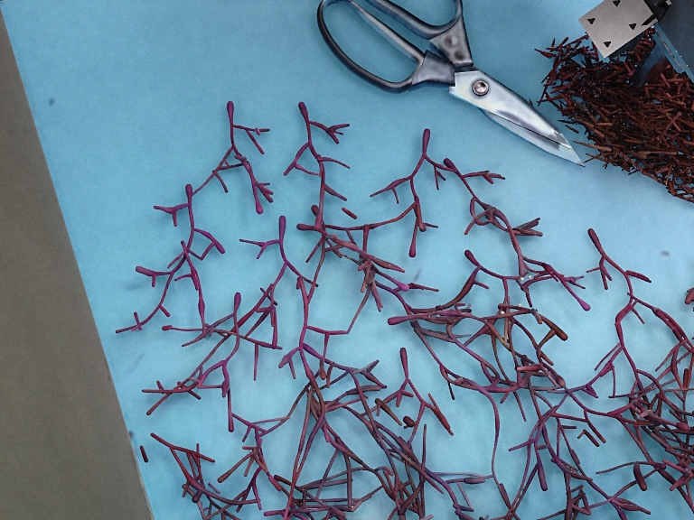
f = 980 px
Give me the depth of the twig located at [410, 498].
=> Maybe 59.4 centimeters.
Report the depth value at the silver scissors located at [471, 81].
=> That's 66.1 centimeters.
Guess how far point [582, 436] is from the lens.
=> Roughly 61.3 centimeters.
